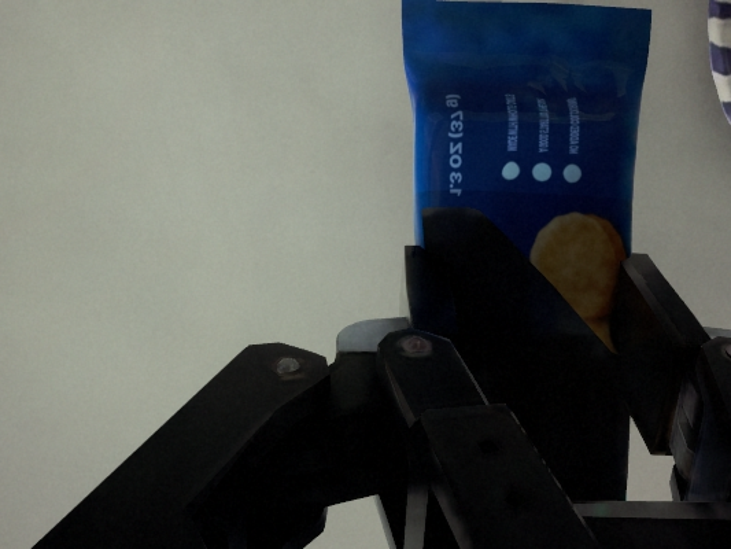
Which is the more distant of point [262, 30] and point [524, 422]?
Point [262, 30].
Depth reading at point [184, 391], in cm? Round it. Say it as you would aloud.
Twenty-nine centimetres.
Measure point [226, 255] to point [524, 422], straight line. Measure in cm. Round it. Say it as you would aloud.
Fourteen centimetres.
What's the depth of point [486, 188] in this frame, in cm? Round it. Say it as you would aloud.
Sixteen centimetres.
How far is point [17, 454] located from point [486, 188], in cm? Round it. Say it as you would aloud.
Twenty-one centimetres.
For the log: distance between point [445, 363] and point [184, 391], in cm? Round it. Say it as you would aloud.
Eighteen centimetres.
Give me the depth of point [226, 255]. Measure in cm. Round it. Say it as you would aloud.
Twenty-eight centimetres.
